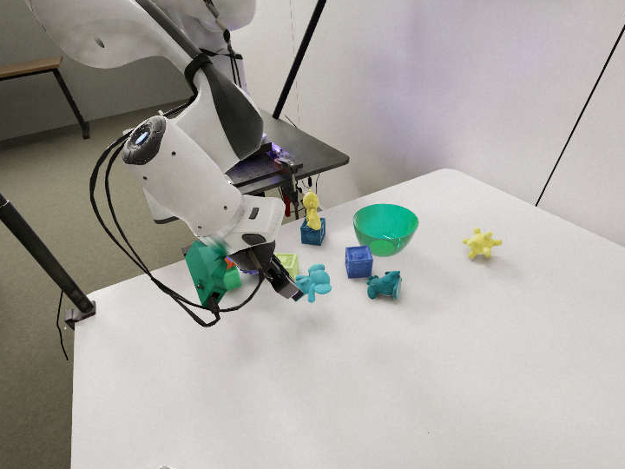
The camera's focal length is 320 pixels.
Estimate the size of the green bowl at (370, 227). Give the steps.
True span ≈ 13.8 cm
Edges: (354, 230), (416, 230)
Span in pixels = 416 - 354 = 62 px
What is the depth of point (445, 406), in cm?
51.5
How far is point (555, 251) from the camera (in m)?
0.748
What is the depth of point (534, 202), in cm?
88.6
